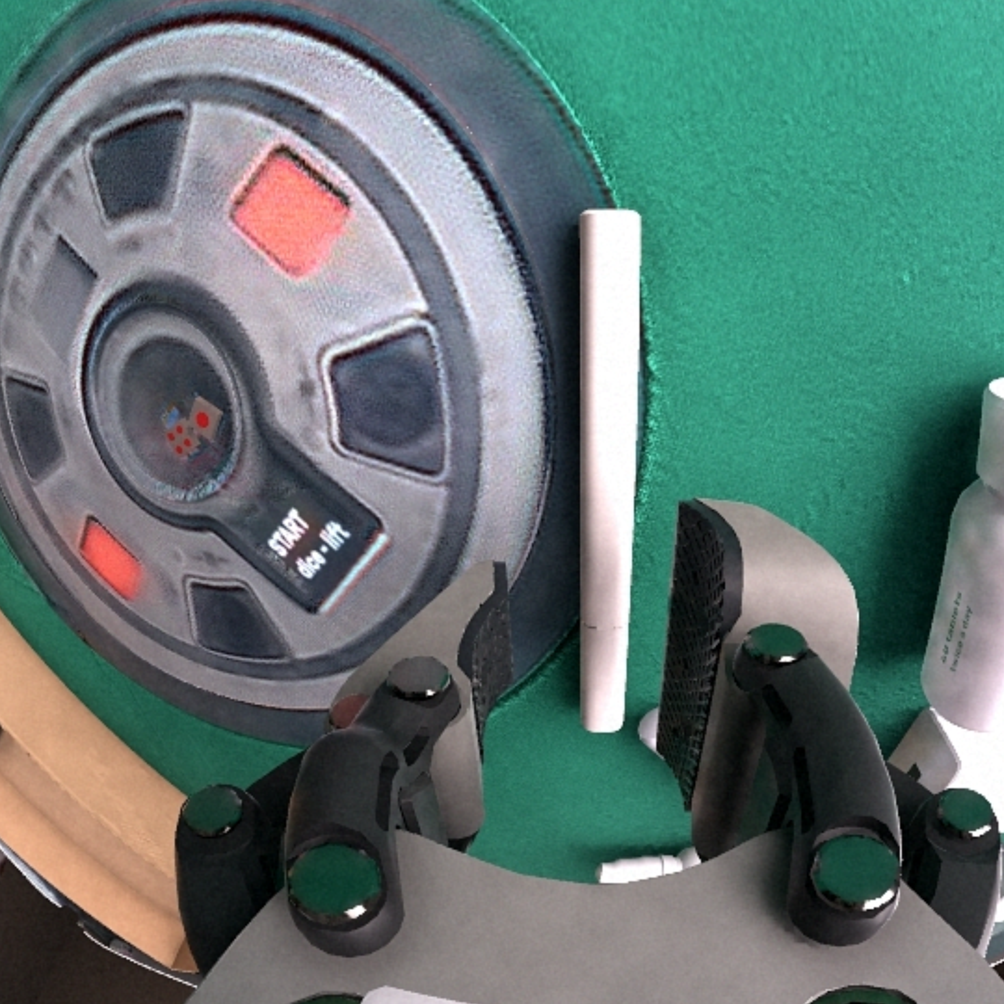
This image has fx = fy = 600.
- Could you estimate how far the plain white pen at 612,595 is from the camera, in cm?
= 13.2
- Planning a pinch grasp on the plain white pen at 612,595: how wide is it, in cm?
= 1.1
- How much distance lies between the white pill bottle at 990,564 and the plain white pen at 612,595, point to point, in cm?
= 8.8
